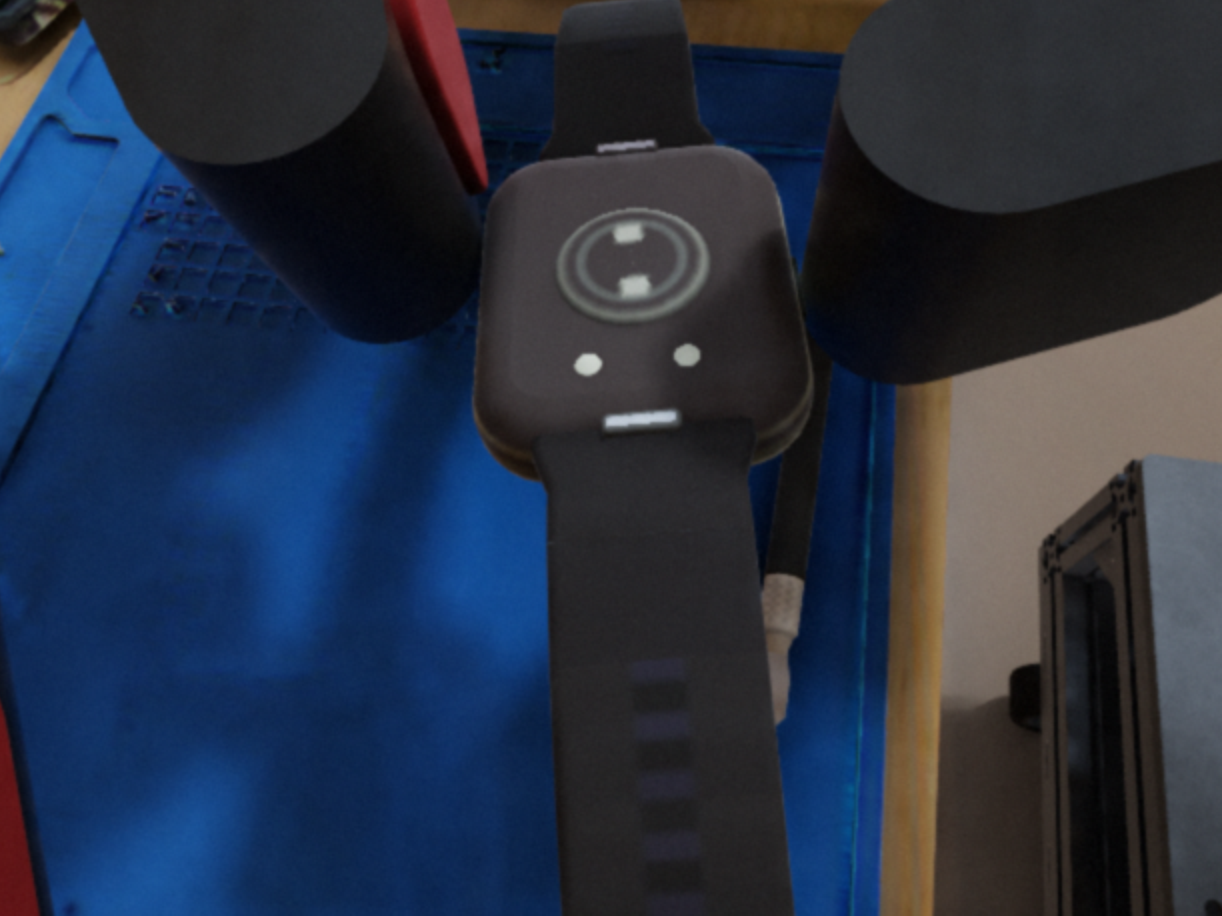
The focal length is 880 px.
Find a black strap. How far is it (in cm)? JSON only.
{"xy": [639, 755], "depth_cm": 8.0}
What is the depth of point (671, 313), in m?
0.098
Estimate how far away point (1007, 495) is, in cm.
97.4
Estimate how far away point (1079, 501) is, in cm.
96.9
